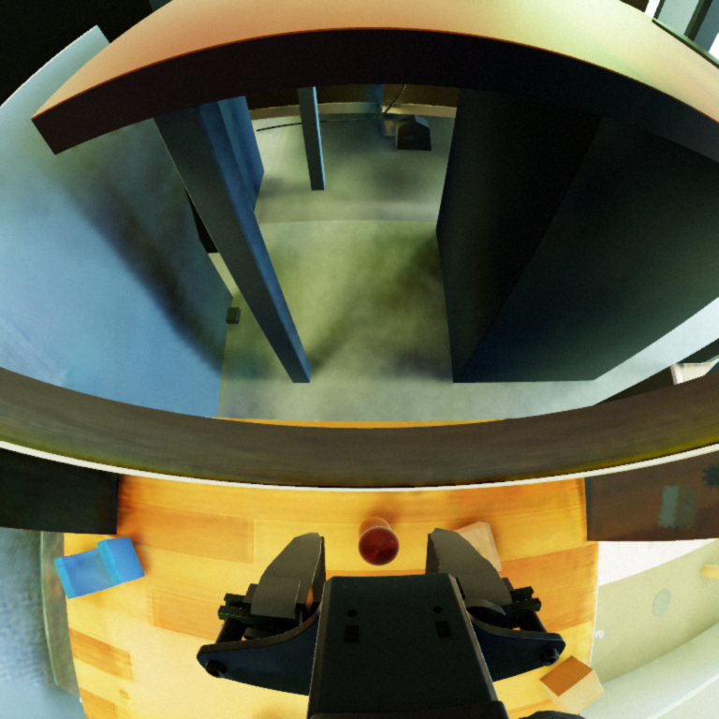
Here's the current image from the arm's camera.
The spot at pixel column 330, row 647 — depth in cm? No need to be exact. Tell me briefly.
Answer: Depth: 5 cm.
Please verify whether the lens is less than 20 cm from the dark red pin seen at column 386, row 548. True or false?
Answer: True.
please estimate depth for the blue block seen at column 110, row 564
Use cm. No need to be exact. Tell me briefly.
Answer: 16 cm.
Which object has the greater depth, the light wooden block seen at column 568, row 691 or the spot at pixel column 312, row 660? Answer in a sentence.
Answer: It would be the light wooden block seen at column 568, row 691.
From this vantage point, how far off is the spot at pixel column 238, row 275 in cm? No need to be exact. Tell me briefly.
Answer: Close to 40 cm.
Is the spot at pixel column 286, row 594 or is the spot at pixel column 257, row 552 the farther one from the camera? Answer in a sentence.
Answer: The spot at pixel column 257, row 552 sits farther back.
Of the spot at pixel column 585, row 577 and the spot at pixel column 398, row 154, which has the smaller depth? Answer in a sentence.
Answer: The closer one is the spot at pixel column 585, row 577.
